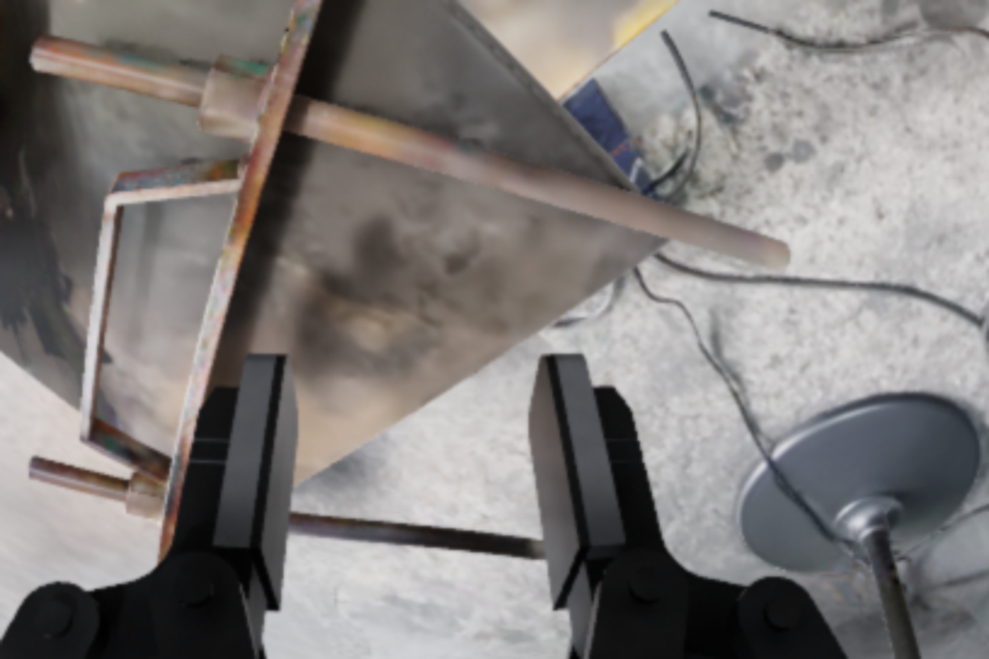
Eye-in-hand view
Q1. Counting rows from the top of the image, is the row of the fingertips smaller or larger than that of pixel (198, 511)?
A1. smaller

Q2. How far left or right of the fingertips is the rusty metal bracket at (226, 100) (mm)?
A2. 47 millimetres to the left

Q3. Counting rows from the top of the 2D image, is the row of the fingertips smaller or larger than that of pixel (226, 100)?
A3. larger

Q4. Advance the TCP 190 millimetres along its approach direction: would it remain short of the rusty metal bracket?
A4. no

